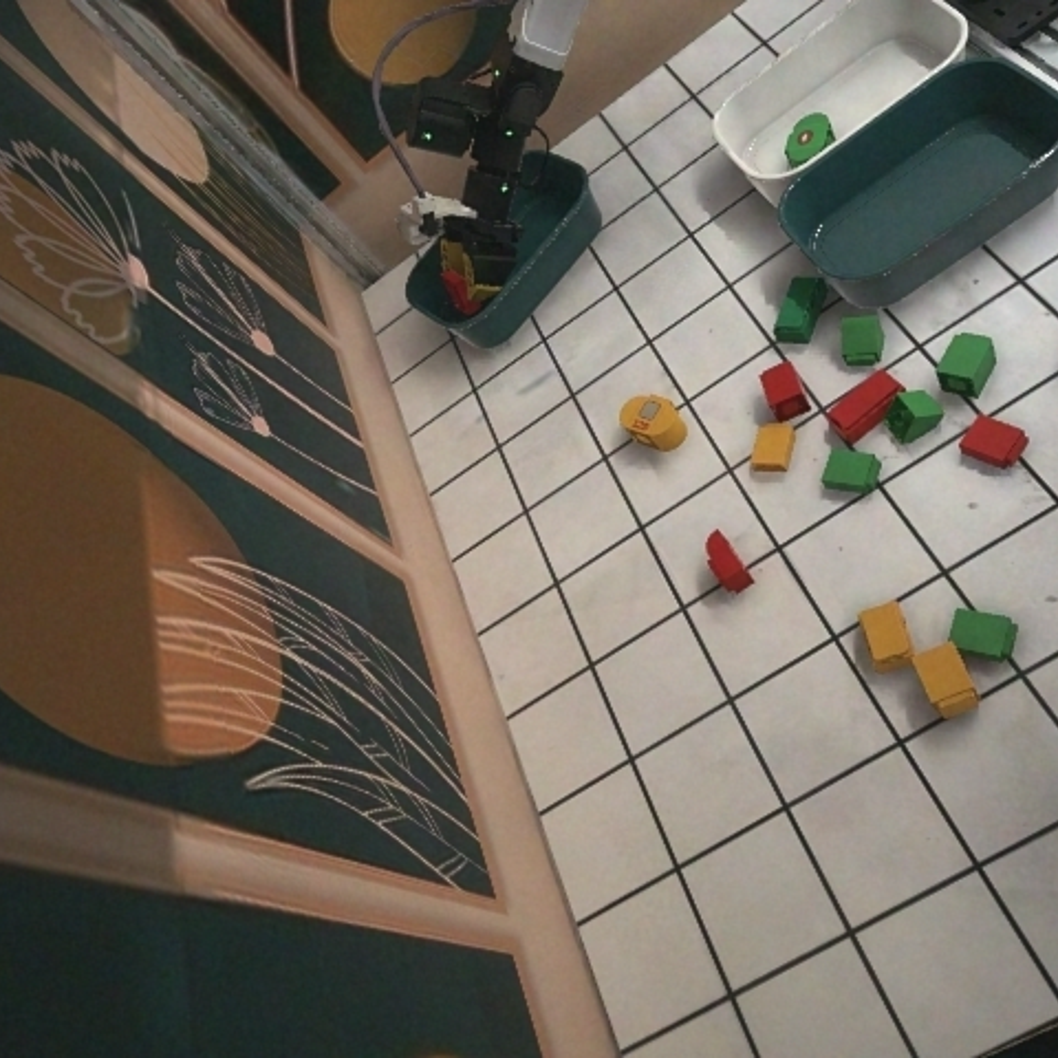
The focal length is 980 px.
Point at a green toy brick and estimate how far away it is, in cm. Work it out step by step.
Location: (973, 355)
Edge pixels: (952, 394), (981, 335)
Size in the image = sqrt((981 - 952)**2 + (394 - 335)**2) = 66 px
Physical size ~ 5.4 cm
Depth = focal length * physical size / size in the image = 980 * 5.4 / 66 = 80.2 cm
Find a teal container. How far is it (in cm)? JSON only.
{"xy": [957, 201], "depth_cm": 92.0}
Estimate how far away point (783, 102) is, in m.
1.069
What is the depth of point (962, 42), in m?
0.920
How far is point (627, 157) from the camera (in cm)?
119.2
